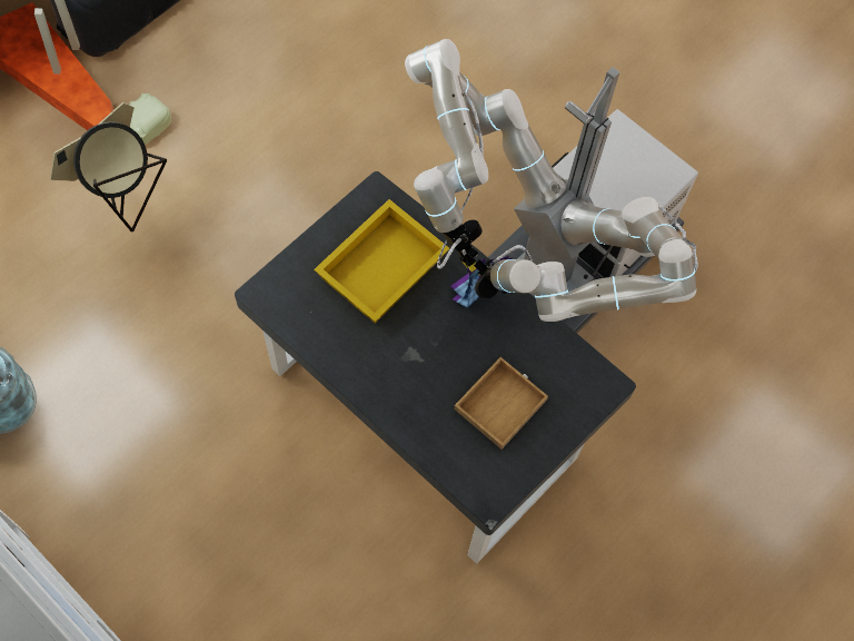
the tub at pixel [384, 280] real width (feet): 1.3
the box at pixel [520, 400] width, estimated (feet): 0.8
